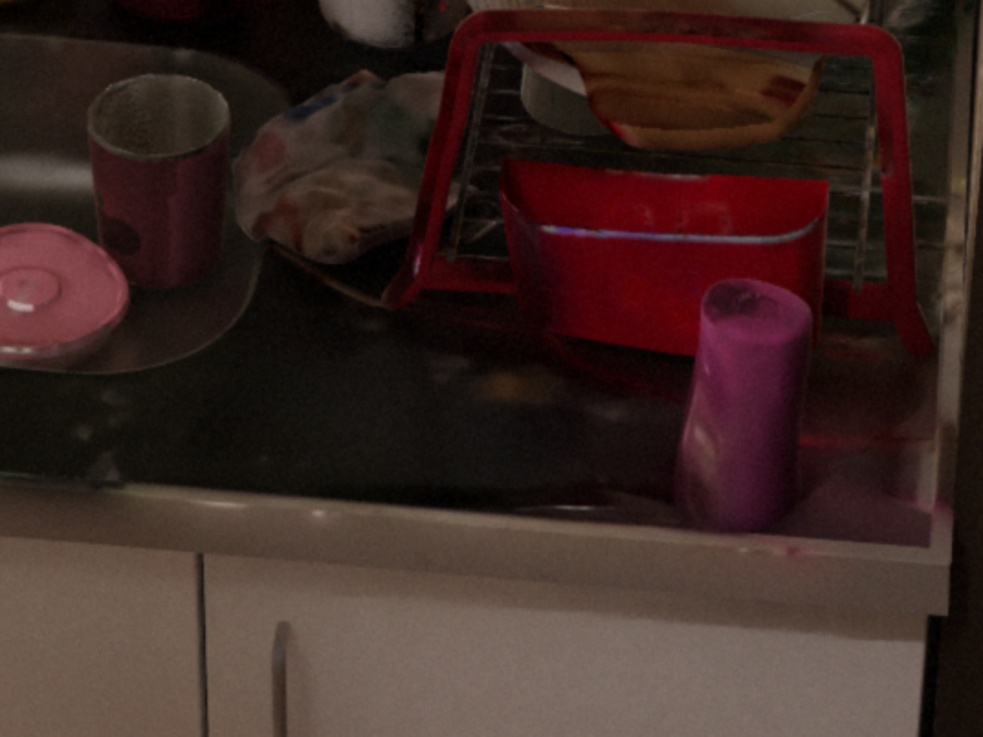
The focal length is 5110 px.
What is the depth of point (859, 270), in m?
2.749
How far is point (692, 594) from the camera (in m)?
2.697
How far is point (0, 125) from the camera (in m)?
3.041
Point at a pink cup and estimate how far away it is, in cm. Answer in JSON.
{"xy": [728, 448], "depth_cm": 261.2}
